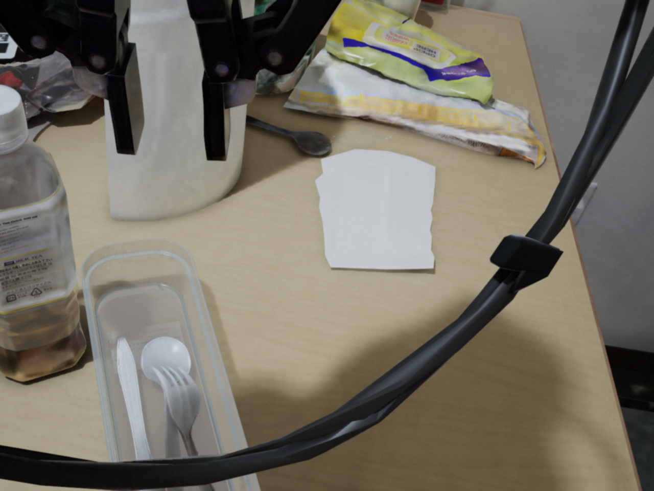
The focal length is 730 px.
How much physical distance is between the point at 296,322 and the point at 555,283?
0.249 m

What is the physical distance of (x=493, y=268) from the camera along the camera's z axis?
2.216ft

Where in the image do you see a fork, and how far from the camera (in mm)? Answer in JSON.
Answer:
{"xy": [181, 410], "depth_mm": 497}

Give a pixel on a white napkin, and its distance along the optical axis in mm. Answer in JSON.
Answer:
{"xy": [391, 207], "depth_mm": 708}

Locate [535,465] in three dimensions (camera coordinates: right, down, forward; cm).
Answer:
(15.2, 16.0, 53.6)

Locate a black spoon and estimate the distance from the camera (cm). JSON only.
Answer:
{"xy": [323, 142], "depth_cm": 76.3}

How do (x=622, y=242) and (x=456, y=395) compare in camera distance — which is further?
(x=622, y=242)

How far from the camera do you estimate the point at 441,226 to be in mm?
705

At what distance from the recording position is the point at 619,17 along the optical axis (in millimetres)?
1064

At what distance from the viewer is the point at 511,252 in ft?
0.522

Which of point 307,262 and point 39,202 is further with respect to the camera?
point 307,262

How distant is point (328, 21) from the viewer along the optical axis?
0.954m

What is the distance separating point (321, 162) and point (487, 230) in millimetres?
177

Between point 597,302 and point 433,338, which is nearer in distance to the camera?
point 433,338

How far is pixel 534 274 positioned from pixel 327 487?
37.1cm

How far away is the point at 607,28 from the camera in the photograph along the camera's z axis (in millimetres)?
1078

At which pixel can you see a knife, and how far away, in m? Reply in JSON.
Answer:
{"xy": [136, 423], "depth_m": 0.496}

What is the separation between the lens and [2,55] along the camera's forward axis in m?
0.705

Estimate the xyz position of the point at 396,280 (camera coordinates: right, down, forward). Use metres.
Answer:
(0.061, 0.031, 0.645)

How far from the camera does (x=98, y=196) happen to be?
0.660 meters

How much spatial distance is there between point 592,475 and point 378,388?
432mm
